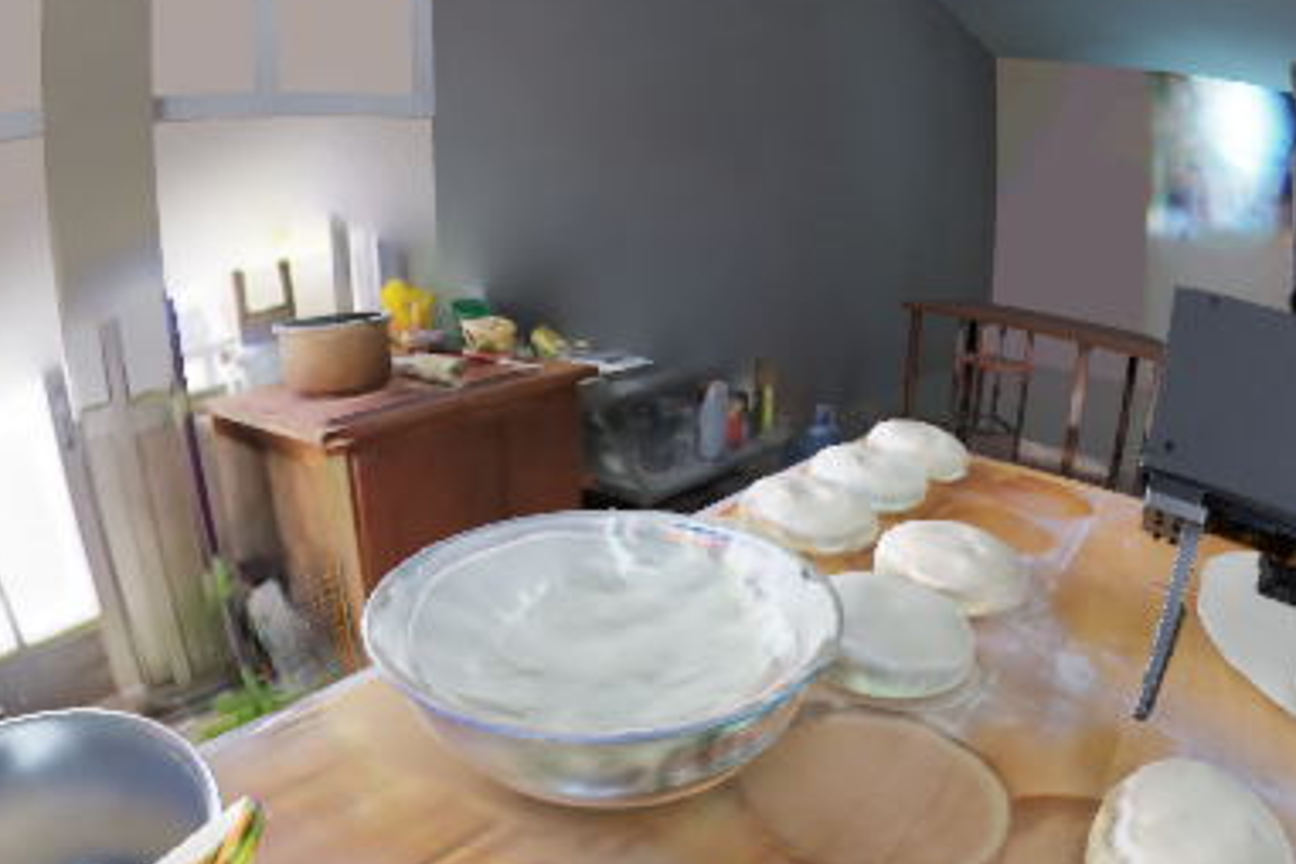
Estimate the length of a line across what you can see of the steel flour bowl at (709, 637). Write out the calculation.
Physical size: about 17.6 cm
Edge pixels: (371, 658), (833, 658)
Size in the image = 833 - 371 = 462 px
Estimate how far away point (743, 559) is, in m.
0.378
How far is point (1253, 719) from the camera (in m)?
0.280
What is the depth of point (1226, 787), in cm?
20.3
